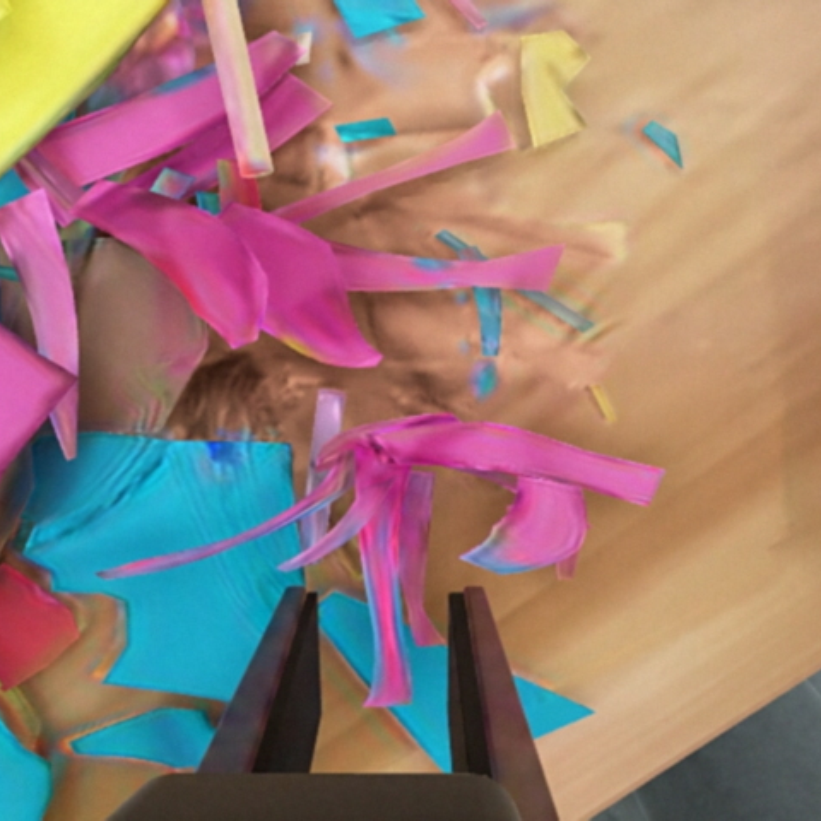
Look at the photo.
> Could you tell me the side and height adjustment to line the gripper up with the long blue offcut @ <177, 729>?
A. 5.3 centimeters to the right, then 3.4 centimeters up
B. 5.3 centimeters to the left, then 3.4 centimeters down
C. 5.3 centimeters to the left, then 3.4 centimeters up
D. 5.3 centimeters to the right, then 3.4 centimeters down
B
> Could you tell me the side and height adjustment to line the gripper up with the pink fringe @ <279, 283>?
A. 2.0 centimeters to the left, then 7.5 centimeters down
B. 2.0 centimeters to the left, then 7.5 centimeters up
B
> Could you tell me the side and height adjustment to line the gripper up with the yellow paper scrap @ <551, 105>?
A. 3.3 centimeters to the right, then 10.9 centimeters up
B. 3.3 centimeters to the right, then 10.9 centimeters down
C. 3.3 centimeters to the left, then 10.9 centimeters up
D. 3.3 centimeters to the left, then 10.9 centimeters down
A
> Could you tell me the side and height adjustment to line the gripper up with the spot at pixel <300, 105>?
A. 1.7 centimeters to the left, then 10.9 centimeters down
B. 1.7 centimeters to the left, then 10.9 centimeters up
B
> Could you tell me the side and height adjustment to line the gripper up with the spot at pixel <36, 818>?
A. 8.5 centimeters to the right, then 5.2 centimeters down
B. 8.5 centimeters to the right, then 5.2 centimeters up
C. 8.5 centimeters to the left, then 5.2 centimeters down
D. 8.5 centimeters to the left, then 5.2 centimeters up
C
> Estimate the straight-line distance from the gripper tips to the red paper scrap @ <11, 628>.
A. 9.0 centimeters
B. 17.3 centimeters
C. 33.0 centimeters
A
